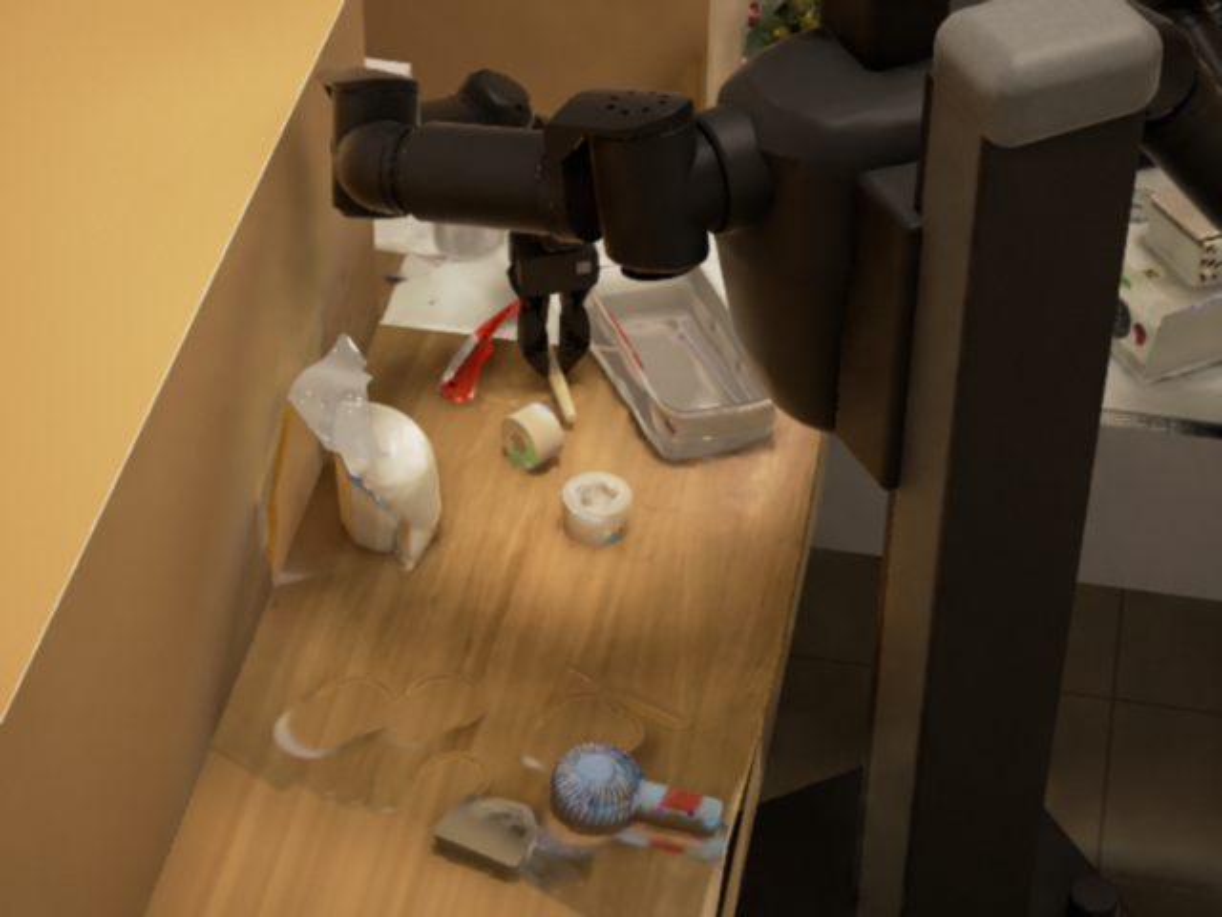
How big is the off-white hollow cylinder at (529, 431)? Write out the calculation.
True size ≈ 5.5 cm
Opposite edges: (518, 411), (546, 460)
Apparent size = √((546 − 518)² + (460 − 411)²) = 56 px
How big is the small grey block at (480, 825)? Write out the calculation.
True size ≈ 8.1 cm
Opposite edges: (447, 813), (532, 846)
Apparent size = √((532 − 447)² + (846 − 813)²) = 91 px
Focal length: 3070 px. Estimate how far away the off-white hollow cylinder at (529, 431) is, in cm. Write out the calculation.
Depth = focal length × true size ÷ apparent size = 3070 × 5.5 ÷ 56 = 301.5 cm
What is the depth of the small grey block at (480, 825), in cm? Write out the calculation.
Depth = focal length × true size ÷ apparent size = 3070 × 8.1 ÷ 91 = 273.3 cm
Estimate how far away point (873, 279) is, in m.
2.470
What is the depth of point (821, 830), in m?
3.299
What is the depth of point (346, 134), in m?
2.628
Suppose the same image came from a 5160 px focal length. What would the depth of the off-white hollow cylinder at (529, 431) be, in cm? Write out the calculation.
Depth = focal length × true size ÷ apparent size = 5160 × 5.5 ÷ 56 = 506.8 cm
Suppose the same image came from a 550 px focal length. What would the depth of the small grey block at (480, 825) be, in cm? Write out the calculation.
Depth = focal length × true size ÷ apparent size = 550 × 8.1 ÷ 91 = 49.0 cm
